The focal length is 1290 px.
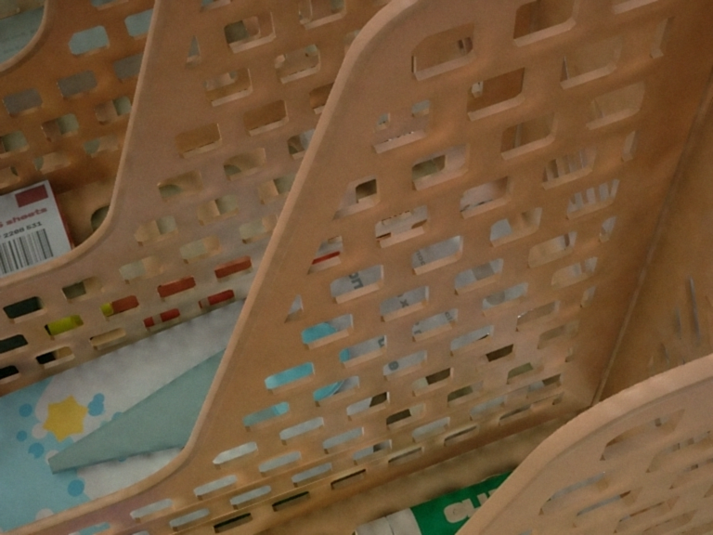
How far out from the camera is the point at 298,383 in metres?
0.350

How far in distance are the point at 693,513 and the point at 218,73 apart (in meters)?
0.171

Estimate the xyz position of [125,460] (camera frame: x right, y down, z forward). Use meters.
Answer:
(-0.081, 0.068, 0.451)

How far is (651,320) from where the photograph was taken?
0.386 m

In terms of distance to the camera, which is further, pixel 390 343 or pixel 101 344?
pixel 101 344

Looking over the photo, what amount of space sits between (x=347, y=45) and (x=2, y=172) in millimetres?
151

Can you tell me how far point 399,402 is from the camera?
1.283 feet

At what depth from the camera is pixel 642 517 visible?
268mm

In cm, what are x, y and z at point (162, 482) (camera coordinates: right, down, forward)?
(-5.6, 6.2, 37.3)

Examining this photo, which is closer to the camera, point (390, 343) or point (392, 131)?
point (390, 343)

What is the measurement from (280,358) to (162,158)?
0.083m

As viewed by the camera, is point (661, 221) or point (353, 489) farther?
point (353, 489)

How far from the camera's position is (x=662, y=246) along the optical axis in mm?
356

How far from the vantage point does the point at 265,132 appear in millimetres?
387

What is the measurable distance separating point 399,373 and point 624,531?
4.56 inches

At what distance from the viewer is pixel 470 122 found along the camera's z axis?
0.264 meters

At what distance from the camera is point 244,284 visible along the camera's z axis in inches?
18.35

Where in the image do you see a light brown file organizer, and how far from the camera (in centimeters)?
[597,350], 42.1 centimeters
